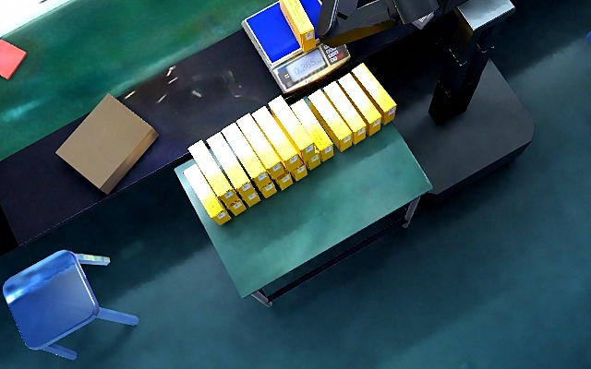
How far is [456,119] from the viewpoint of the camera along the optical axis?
3053mm

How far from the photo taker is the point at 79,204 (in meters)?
2.538

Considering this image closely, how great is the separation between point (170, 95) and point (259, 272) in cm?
75.6

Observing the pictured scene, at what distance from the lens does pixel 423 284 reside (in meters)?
3.124

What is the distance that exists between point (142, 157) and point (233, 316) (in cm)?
95.9

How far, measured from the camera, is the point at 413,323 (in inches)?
121.43

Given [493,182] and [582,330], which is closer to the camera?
[582,330]

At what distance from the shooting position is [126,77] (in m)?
2.654

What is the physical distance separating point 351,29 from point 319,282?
1.303 meters

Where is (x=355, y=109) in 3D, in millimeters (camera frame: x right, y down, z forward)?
(212, -268, 2454)

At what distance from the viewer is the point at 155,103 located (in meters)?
2.617

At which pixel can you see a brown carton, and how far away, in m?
[103, 160], 2.477 m

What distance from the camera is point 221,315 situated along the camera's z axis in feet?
10.348

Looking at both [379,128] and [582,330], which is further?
[582,330]

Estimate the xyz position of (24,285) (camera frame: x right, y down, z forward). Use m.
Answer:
(-1.094, 0.408, 2.784)

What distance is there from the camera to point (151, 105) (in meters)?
2.616

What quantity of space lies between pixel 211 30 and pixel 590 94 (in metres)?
1.845

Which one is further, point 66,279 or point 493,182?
point 493,182

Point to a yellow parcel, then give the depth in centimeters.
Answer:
(294, 16), 239.0 centimeters
